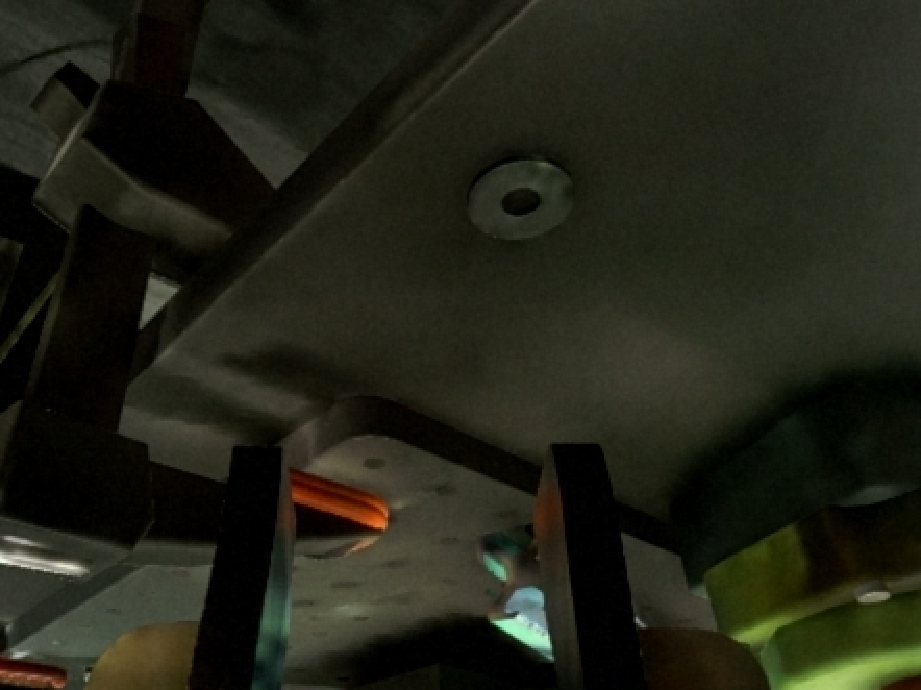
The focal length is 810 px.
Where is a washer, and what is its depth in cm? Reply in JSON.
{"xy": [488, 192], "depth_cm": 14.6}
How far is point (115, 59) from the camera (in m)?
0.26
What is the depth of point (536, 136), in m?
0.14
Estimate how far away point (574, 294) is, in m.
0.17
